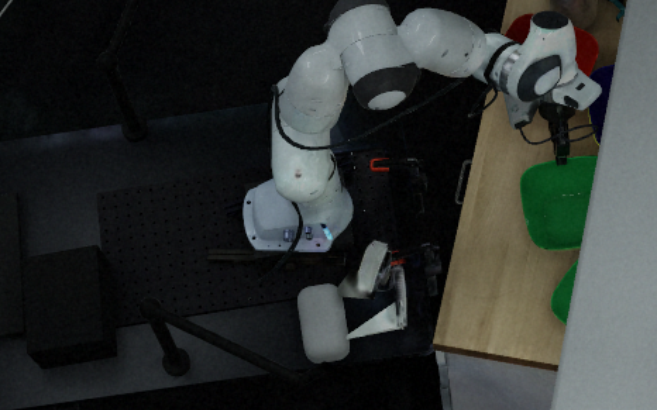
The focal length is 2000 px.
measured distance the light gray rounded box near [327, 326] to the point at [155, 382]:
0.4 metres
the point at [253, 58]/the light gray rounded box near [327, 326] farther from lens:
the point at [253, 58]
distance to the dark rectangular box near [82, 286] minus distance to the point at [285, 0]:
-1.4 metres
